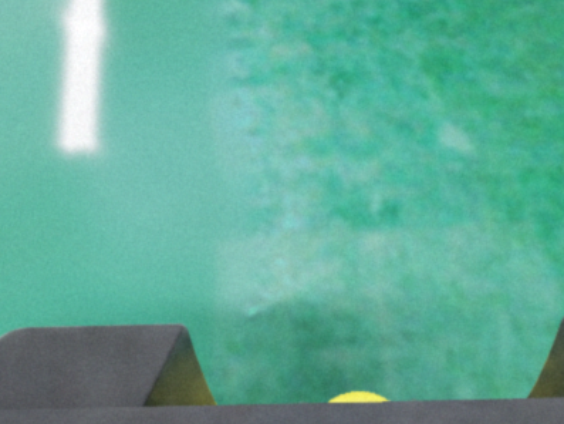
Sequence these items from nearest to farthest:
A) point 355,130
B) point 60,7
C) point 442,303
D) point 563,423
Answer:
point 563,423 < point 442,303 < point 355,130 < point 60,7

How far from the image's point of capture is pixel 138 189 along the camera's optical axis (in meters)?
0.222

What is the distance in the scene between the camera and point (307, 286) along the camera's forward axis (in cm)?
19.7

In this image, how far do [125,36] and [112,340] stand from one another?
0.233 m

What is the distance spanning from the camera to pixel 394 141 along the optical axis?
0.707 feet

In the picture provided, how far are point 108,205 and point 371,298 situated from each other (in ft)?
0.381

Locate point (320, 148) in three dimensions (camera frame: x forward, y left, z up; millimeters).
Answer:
(219, -17, 28)

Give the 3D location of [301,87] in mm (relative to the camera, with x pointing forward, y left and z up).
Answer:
(231, -10, 57)

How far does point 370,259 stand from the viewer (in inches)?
7.78

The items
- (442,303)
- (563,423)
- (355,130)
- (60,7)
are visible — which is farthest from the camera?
(60,7)

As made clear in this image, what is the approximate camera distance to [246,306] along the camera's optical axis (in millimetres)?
197

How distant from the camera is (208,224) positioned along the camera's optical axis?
0.695 feet

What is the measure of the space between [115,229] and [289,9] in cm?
13.4

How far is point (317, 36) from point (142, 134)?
0.094 m

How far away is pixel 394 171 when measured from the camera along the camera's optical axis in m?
0.210

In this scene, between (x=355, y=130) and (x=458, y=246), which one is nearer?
(x=458, y=246)

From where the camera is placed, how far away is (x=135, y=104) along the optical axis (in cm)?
23.8

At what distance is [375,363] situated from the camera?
0.183m

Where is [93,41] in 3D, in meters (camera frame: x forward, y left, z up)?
(0.255, 0.090, 0.082)

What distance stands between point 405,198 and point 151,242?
0.348 feet

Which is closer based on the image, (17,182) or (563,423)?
(563,423)

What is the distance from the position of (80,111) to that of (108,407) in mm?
221
